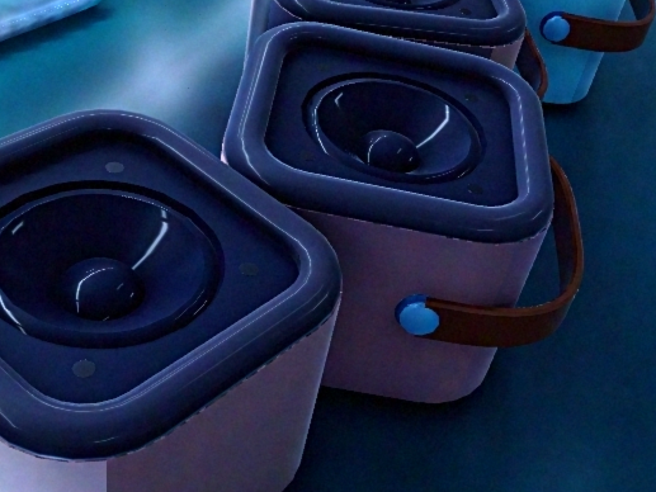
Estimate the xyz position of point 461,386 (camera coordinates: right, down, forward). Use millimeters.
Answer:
(38, 40, 272)

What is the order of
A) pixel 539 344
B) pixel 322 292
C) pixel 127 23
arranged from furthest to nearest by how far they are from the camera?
pixel 127 23 → pixel 539 344 → pixel 322 292

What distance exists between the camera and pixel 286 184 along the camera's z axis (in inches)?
9.08

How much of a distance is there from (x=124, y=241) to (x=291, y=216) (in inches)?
1.49

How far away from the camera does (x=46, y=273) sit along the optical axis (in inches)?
8.35

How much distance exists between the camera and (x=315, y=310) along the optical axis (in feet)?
0.660

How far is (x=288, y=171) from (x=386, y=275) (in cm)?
3.6

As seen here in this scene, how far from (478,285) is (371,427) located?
55 millimetres

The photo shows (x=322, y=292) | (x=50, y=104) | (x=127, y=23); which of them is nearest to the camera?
(x=322, y=292)

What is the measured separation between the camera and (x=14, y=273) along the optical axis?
20.5 cm

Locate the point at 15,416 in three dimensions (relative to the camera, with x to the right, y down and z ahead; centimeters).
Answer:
(-5.4, 3.0, 16.9)

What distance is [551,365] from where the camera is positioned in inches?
11.77

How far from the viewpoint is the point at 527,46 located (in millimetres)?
361

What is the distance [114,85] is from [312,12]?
0.106m

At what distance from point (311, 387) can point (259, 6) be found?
162 mm

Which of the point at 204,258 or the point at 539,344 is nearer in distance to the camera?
the point at 204,258

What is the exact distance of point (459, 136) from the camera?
0.887ft

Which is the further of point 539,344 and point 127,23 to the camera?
point 127,23

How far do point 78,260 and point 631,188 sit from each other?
0.794ft

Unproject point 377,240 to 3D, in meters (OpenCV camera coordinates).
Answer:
(0.012, -0.001, 0.235)

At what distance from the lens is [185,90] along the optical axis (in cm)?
37.8

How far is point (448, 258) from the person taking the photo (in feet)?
0.778
